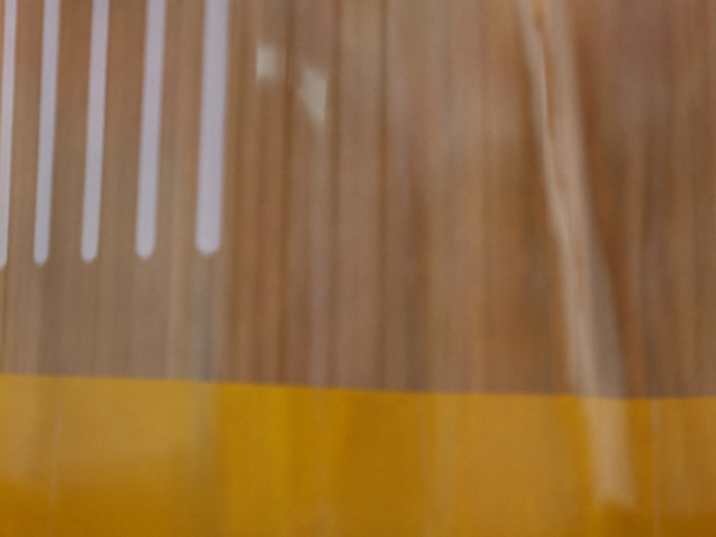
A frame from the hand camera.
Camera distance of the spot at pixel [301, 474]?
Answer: About 6.4 centimeters
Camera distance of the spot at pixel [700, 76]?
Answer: About 8.8 centimeters
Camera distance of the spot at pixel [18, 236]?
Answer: About 8.1 centimeters
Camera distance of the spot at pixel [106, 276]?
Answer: About 7.4 centimeters
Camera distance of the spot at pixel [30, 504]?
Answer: About 7.5 centimeters
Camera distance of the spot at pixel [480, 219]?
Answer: About 7.1 centimeters
